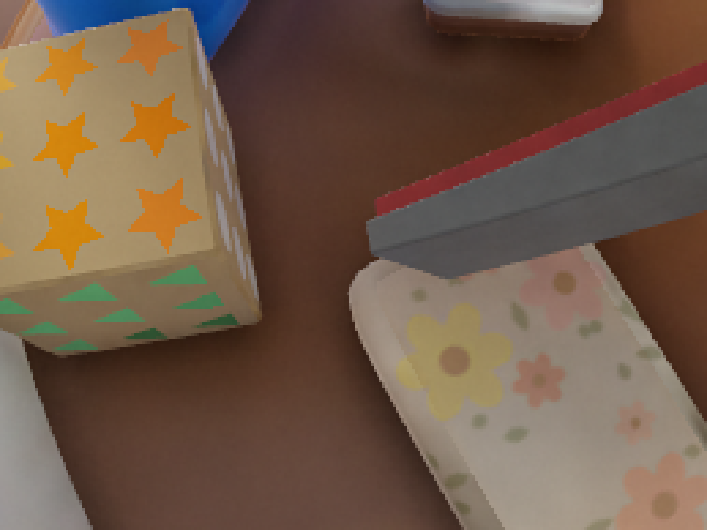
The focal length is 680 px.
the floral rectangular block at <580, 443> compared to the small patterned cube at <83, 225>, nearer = the small patterned cube
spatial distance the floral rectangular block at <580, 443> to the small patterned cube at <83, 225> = 11 cm
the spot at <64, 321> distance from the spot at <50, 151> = 4 cm
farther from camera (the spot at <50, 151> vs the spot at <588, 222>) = the spot at <50, 151>
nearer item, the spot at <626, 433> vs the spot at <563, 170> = the spot at <563, 170>
